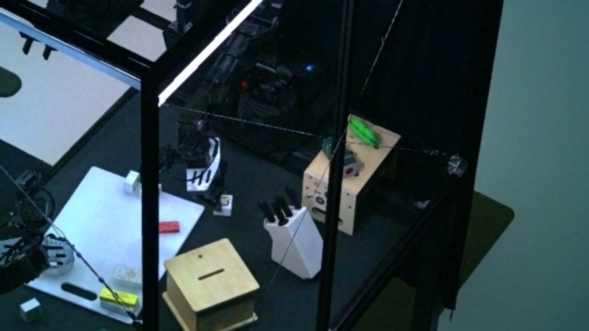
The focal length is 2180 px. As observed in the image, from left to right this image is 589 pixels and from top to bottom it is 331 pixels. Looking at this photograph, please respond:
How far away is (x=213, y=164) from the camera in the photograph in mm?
4412

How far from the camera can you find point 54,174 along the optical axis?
186.80 inches

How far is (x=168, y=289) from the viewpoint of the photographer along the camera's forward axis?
14.740 ft

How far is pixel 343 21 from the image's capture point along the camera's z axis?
148.45 inches

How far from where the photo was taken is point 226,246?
14.701ft

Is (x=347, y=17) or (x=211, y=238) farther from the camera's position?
(x=211, y=238)

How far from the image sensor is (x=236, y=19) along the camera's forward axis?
132.19 inches

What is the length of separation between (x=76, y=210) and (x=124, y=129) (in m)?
0.266

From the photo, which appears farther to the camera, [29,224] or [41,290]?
[41,290]

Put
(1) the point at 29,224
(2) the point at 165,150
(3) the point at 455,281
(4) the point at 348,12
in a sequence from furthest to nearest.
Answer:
(3) the point at 455,281, (2) the point at 165,150, (1) the point at 29,224, (4) the point at 348,12

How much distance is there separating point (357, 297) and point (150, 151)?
4.383 ft

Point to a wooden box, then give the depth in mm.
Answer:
[215,268], 4439 mm

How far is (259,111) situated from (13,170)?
2.019ft

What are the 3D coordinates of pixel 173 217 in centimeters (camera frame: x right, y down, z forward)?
(-26.0, 11.2, 466.6)

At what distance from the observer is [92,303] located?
4.494m

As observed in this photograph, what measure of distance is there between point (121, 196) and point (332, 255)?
65.1 centimetres

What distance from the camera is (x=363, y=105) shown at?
4.898 m

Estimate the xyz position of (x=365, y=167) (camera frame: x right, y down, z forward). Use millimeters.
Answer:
(152, 5, 4626)
